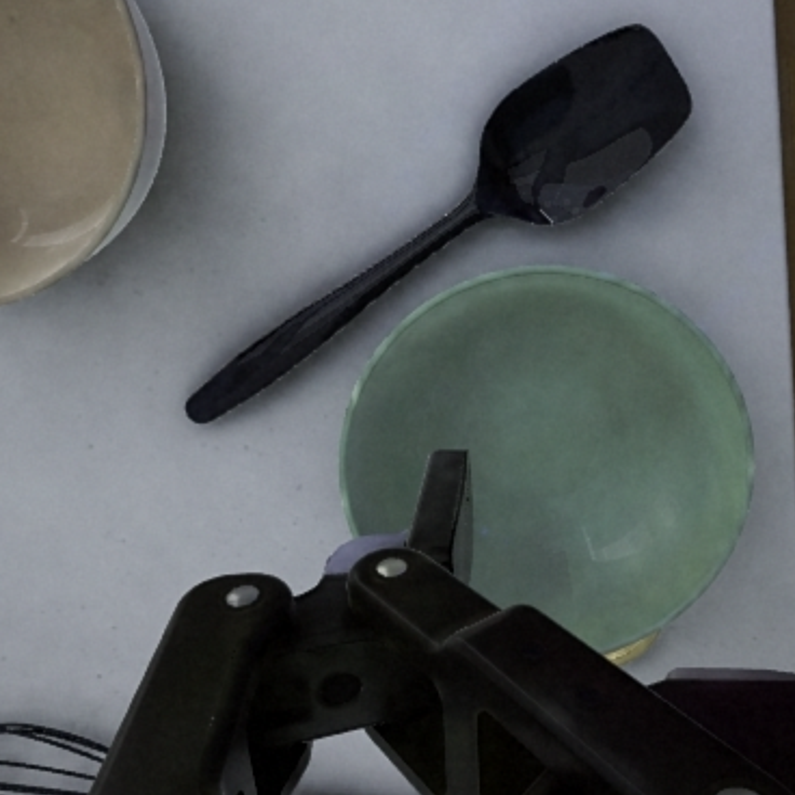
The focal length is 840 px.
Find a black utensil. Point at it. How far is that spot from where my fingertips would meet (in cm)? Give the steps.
Where the fingertips would meet: at (689, 461), depth: about 17.0 cm
Black utensil: at (580, 113), depth: about 33.0 cm
Ahead = object depth - fingertip depth = 33.0 - 17.0 = 16.0 cm
Right of the fingertips: about -1.2 cm
Down from the fingertips: about -12.6 cm
Straight-line distance = sqrt(ahead^2 + right^2 + down^2) = sqrt(16.0^2 + (-1.2)^2 + (-12.6)^2) = 20.4 cm
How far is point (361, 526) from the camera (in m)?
0.311
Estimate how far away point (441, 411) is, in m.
0.363
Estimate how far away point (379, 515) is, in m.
0.325
